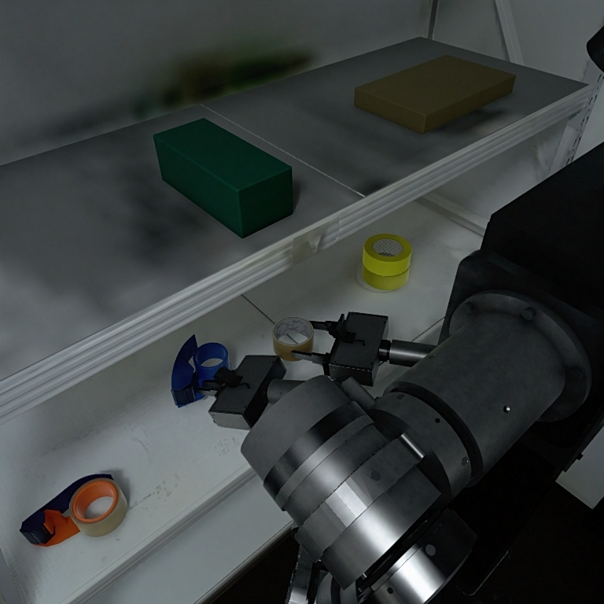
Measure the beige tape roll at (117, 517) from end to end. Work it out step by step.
Actual size ≈ 9.6 cm
Opposite edges: (85, 482), (110, 532)
Size in pixels = √((110 − 85)² + (532 − 482)²) = 56 px
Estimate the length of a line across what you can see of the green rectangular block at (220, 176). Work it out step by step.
Actual size ≈ 11.8 cm
Opposite edges: (199, 206), (246, 142)
Size in pixels = √((246 − 199)² + (206 − 142)²) = 79 px
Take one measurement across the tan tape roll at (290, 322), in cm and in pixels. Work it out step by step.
Actual size ≈ 9.7 cm
Opposite edges: (292, 316), (292, 361)
Size in pixels = 361 − 316 = 45 px
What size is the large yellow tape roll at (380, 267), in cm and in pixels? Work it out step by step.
Actual size ≈ 12.1 cm
Opposite edges: (363, 252), (410, 257)
Size in pixels = √((410 − 363)² + (257 − 252)²) = 47 px
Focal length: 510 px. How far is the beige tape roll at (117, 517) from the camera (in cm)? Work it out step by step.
Distance from the camera = focal length × actual size ÷ size in pixels = 510 × 9.6 ÷ 56 = 87.4 cm
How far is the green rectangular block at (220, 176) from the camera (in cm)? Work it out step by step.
Distance from the camera = focal length × actual size ÷ size in pixels = 510 × 11.8 ÷ 79 = 76.2 cm
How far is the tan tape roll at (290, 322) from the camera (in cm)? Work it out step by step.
Distance from the camera = focal length × actual size ÷ size in pixels = 510 × 9.7 ÷ 45 = 109.9 cm
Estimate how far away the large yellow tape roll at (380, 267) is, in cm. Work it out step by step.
Distance from the camera = focal length × actual size ÷ size in pixels = 510 × 12.1 ÷ 47 = 131.3 cm
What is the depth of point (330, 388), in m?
0.394
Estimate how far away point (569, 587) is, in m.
1.696
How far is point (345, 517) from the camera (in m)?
0.332
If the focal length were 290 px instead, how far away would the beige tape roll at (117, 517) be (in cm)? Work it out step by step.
Distance from the camera = focal length × actual size ÷ size in pixels = 290 × 9.6 ÷ 56 = 49.7 cm
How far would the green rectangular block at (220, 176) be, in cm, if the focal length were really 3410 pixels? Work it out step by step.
Distance from the camera = focal length × actual size ÷ size in pixels = 3410 × 11.8 ÷ 79 = 509.3 cm
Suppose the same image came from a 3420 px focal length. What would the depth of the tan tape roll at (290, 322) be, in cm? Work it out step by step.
Distance from the camera = focal length × actual size ÷ size in pixels = 3420 × 9.7 ÷ 45 = 737.2 cm
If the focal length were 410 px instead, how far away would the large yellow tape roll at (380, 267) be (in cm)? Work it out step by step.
Distance from the camera = focal length × actual size ÷ size in pixels = 410 × 12.1 ÷ 47 = 105.6 cm
